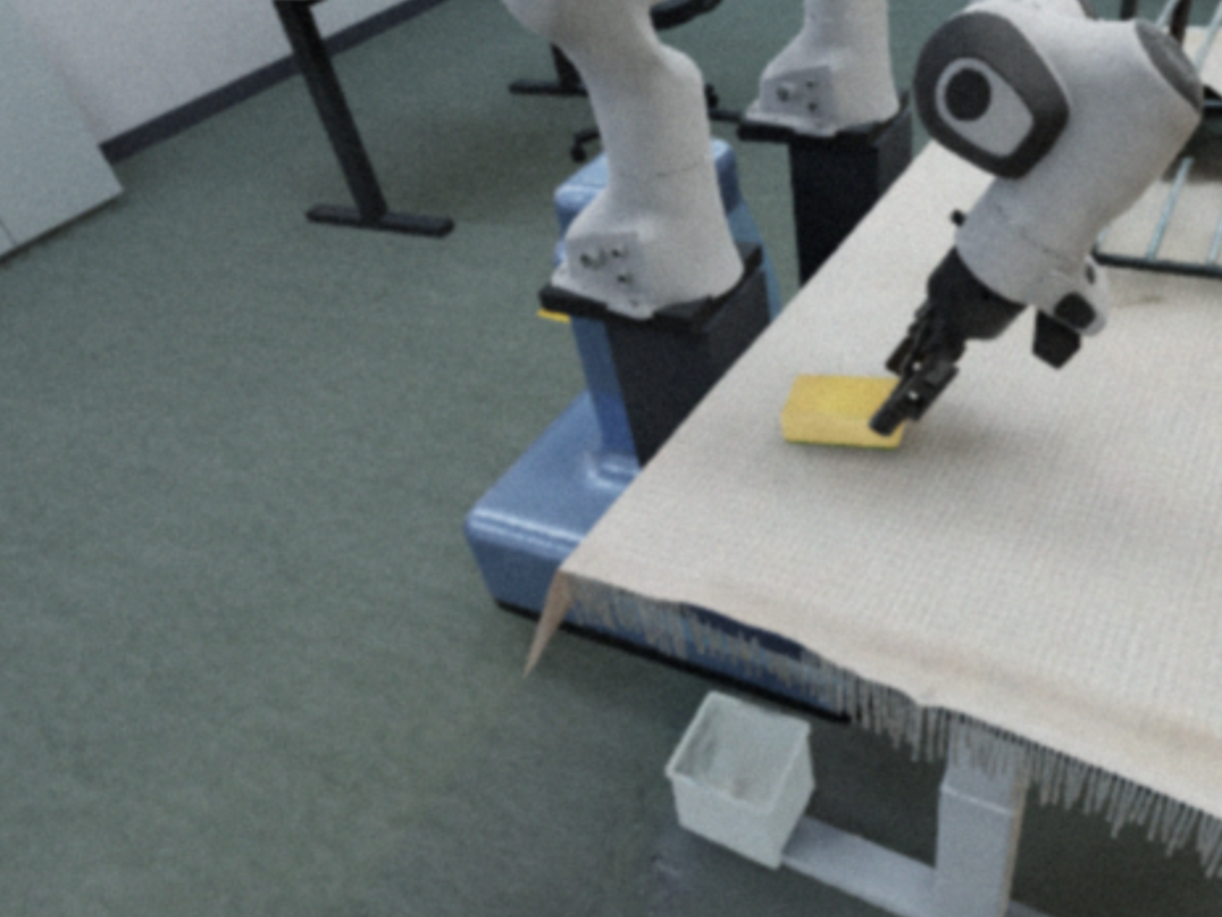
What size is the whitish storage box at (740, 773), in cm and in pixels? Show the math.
Actual span: about 21.1 cm
Edges: (712, 840), (769, 709)
Apparent span = sqrt((769 - 712)^2 + (840 - 709)^2) = 143 px
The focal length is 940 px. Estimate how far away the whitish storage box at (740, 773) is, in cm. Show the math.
Distance = focal length * actual span / apparent span = 940 * 21.1 / 143 = 138.7 cm
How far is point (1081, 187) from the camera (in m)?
0.622
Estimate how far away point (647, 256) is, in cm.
98.2
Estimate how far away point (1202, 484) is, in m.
0.750
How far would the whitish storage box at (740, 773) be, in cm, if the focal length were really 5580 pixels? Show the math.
Distance = focal length * actual span / apparent span = 5580 * 21.1 / 143 = 823.3 cm
